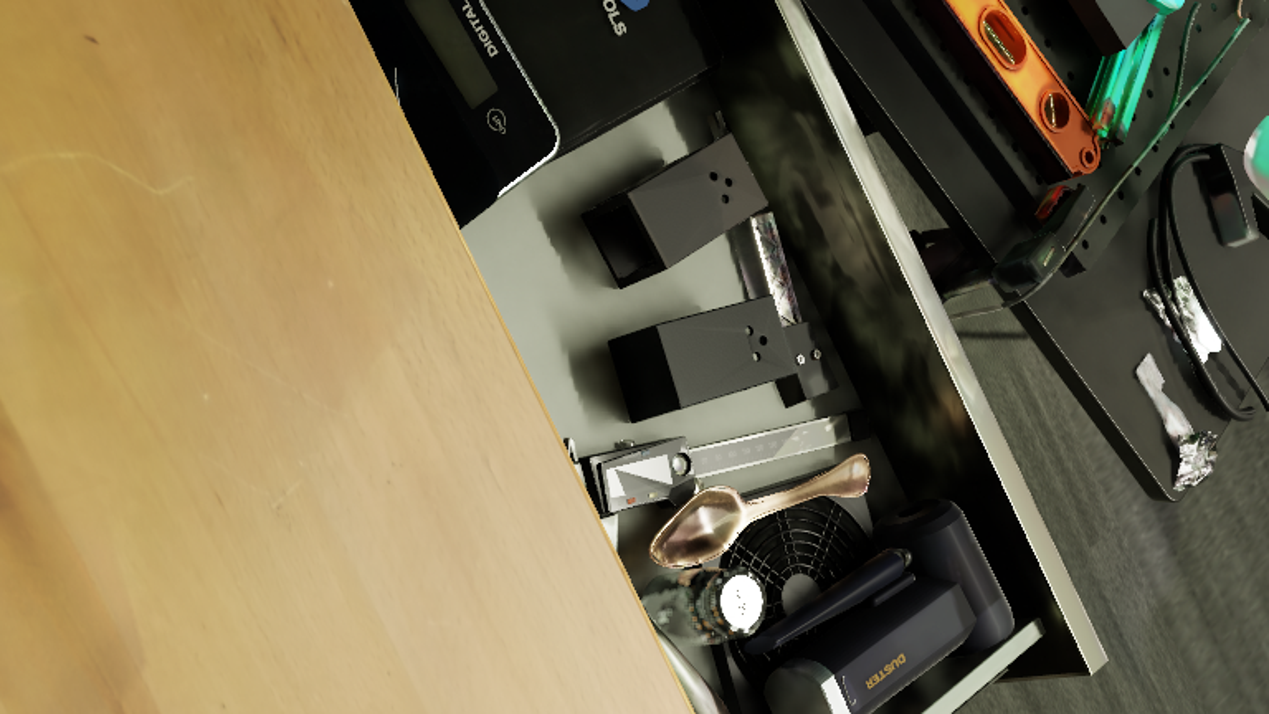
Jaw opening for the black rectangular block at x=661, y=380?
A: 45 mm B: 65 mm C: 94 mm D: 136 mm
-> A
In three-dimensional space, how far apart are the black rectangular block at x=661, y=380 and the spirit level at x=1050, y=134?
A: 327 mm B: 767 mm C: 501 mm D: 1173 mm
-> A
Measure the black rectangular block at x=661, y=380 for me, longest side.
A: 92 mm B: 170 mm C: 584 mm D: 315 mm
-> A
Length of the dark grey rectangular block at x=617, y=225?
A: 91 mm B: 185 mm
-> A
